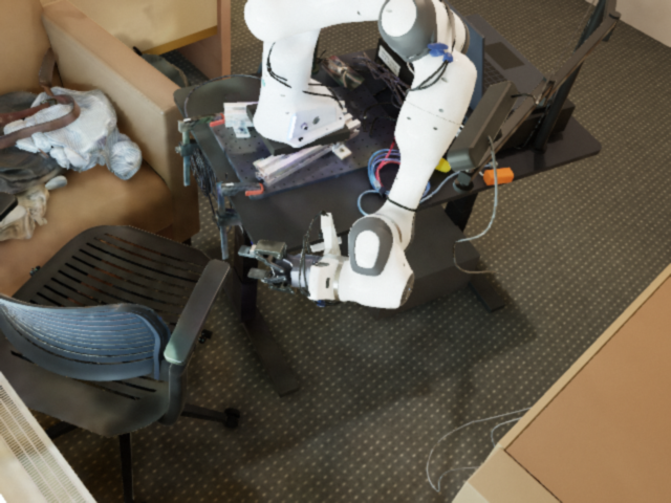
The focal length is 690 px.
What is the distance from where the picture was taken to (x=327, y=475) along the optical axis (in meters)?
1.966

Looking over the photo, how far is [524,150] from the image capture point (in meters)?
1.837

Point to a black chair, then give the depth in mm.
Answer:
(107,333), 1353 mm

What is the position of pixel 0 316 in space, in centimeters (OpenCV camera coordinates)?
(-73.7, 14.4, 151.9)

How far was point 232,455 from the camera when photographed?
1.970 metres

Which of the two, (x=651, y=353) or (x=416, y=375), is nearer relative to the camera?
(x=651, y=353)

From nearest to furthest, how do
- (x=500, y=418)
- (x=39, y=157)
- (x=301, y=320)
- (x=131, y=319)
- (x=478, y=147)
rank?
(x=478, y=147)
(x=131, y=319)
(x=39, y=157)
(x=500, y=418)
(x=301, y=320)

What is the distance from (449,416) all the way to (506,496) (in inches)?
39.39

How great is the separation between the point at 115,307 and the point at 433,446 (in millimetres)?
1187

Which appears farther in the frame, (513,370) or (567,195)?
(567,195)

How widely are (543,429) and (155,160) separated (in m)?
1.332

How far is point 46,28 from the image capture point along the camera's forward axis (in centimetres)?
206.1

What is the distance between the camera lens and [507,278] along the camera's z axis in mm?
2512

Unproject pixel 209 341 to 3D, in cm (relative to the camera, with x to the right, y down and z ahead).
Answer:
(-40.2, 28.5, 220.0)

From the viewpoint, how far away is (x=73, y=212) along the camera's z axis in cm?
189.0

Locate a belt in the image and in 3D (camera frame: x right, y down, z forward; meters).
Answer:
(56, 124), at (-0.753, -0.343, 1.861)

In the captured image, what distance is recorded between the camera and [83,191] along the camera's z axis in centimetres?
192.6

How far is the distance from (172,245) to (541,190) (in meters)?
1.643

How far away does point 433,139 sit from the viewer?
3.976ft
